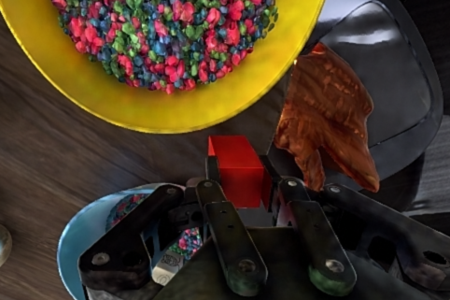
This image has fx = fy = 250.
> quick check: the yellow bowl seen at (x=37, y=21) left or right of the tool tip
I'd say left.
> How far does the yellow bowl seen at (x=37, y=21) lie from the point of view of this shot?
I'd say 15.1 cm.
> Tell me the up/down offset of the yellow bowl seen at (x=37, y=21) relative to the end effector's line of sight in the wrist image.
Offset is 8.7 cm up.
